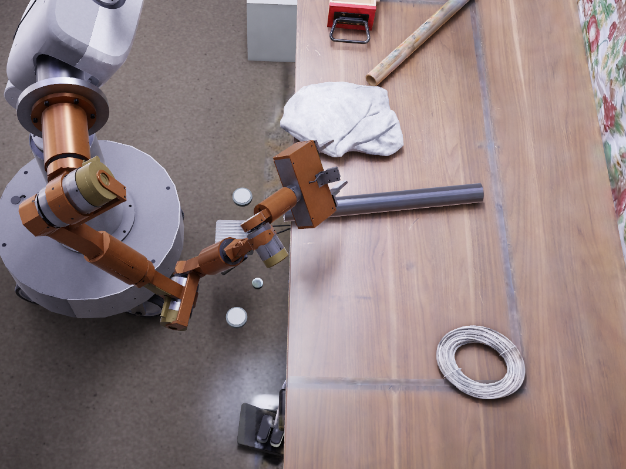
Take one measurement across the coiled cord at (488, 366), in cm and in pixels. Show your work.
True size: about 17.9 cm
Edges: (443, 337), (519, 387)
Apparent size = sqrt((519 - 443)^2 + (387 - 337)^2) = 91 px
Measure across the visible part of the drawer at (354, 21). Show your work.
True size: about 11.5 cm
Edges: (327, 21), (373, 21)
Apparent size = 373 - 327 = 46 px
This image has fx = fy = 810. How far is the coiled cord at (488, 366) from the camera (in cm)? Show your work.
Distance = focal length * true size / apparent size = 810 * 17.9 / 91 = 159.3 cm
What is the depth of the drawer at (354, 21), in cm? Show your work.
Distance = focal length * true size / apparent size = 810 * 11.5 / 46 = 202.5 cm
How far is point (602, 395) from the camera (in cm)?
164.2
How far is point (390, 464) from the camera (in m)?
1.562
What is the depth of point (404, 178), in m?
1.860
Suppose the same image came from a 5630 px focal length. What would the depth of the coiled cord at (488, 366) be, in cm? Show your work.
Distance = focal length * true size / apparent size = 5630 * 17.9 / 91 = 1107.4 cm
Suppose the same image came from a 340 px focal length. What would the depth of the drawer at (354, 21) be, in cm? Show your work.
Distance = focal length * true size / apparent size = 340 * 11.5 / 46 = 85.0 cm
